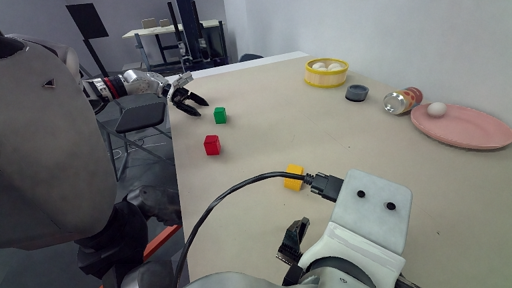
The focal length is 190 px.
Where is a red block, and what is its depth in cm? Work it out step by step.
Position in the image: (210, 144)
Opposite edges: (212, 135), (212, 155)
Size in pixels = 155 - 135 = 20 px
Physical size ≈ 5.1 cm
Depth = focal length * physical size / size in pixels = 190 * 5.1 / 20 = 48.4 cm
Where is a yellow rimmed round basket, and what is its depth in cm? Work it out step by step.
Position in the image: (329, 80)
Opposite edges: (305, 73), (346, 73)
Size in pixels = 346 - 305 = 41 px
Physical size ≈ 15.3 cm
Depth = focal length * physical size / size in pixels = 190 * 15.3 / 41 = 70.9 cm
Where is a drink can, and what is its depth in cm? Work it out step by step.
Position in the image: (394, 105)
Opposite edges: (399, 89), (407, 110)
Size in pixels = sqrt((407 - 399)^2 + (110 - 89)^2) = 22 px
Physical size ≈ 6.3 cm
Depth = focal length * physical size / size in pixels = 190 * 6.3 / 22 = 54.4 cm
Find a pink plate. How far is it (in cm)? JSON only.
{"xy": [447, 127], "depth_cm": 50.1}
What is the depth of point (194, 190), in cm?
40.3
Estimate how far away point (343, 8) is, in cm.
80.4
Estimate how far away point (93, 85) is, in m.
0.502
